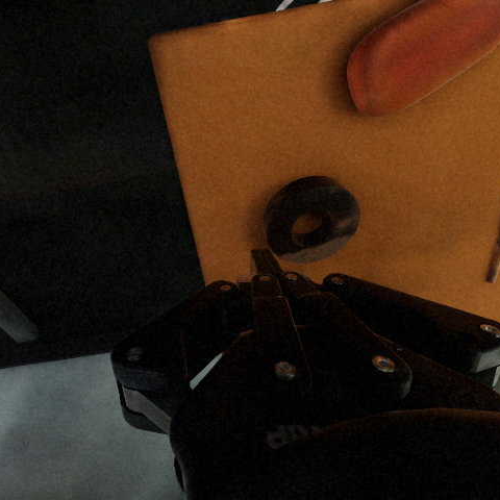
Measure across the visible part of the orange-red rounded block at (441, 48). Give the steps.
True span ≈ 4.7 cm
Edge pixels: (412, 4), (459, 74)
Span in the image = sqrt((459 - 412)^2 + (74 - 4)^2) = 84 px
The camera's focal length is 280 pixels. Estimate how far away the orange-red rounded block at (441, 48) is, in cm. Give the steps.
Distance from the camera = focal length * true span / span in the image = 280 * 4.7 / 84 = 15.7 cm
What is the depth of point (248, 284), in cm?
13.1
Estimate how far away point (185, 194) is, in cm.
21.4
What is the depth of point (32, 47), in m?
0.586
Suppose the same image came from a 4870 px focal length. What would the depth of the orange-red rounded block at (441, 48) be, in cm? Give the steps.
Distance from the camera = focal length * true span / span in the image = 4870 * 4.7 / 84 = 272.5 cm
